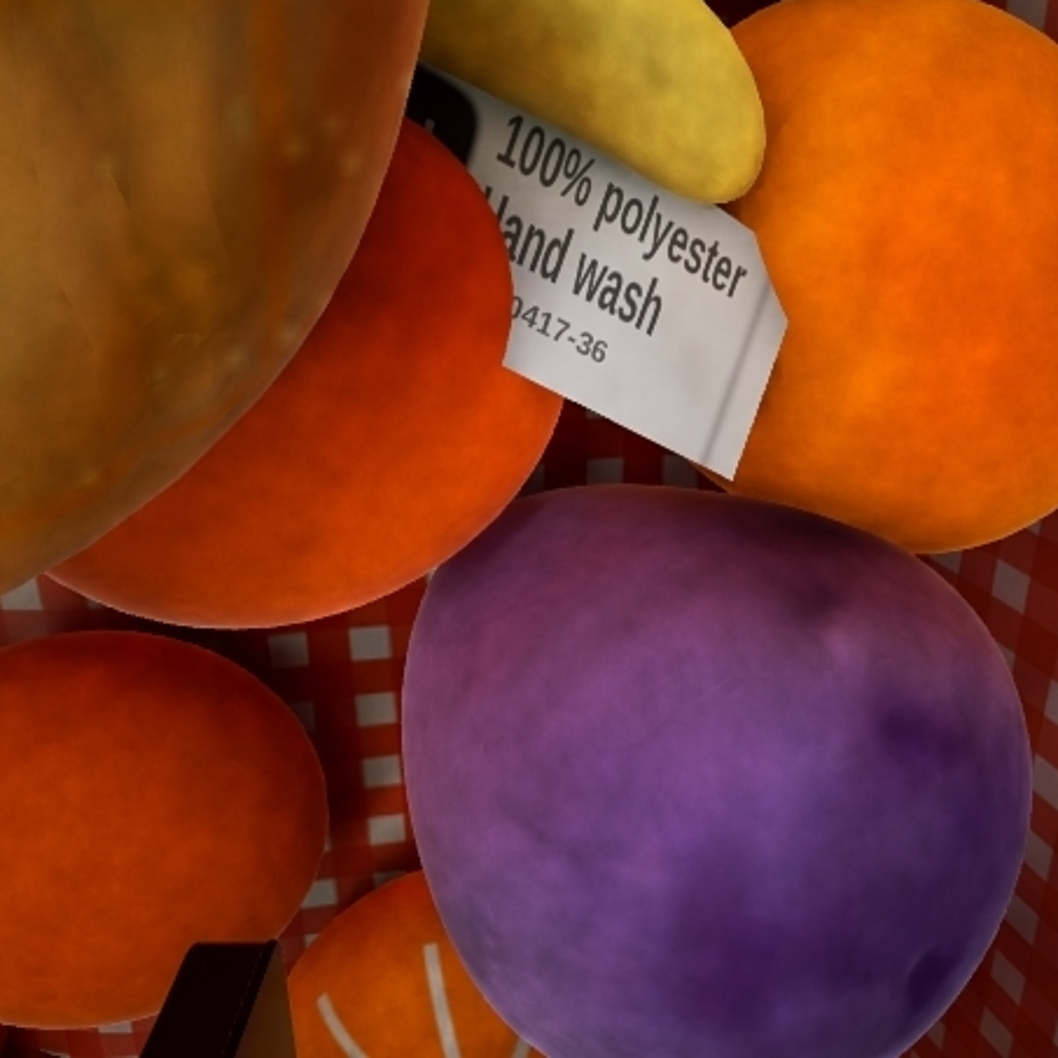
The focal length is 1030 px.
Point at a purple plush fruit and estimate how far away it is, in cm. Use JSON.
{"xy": [771, 855], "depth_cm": 7.9}
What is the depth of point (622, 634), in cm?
8.5
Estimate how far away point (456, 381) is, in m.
0.072
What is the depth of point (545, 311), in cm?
7.6
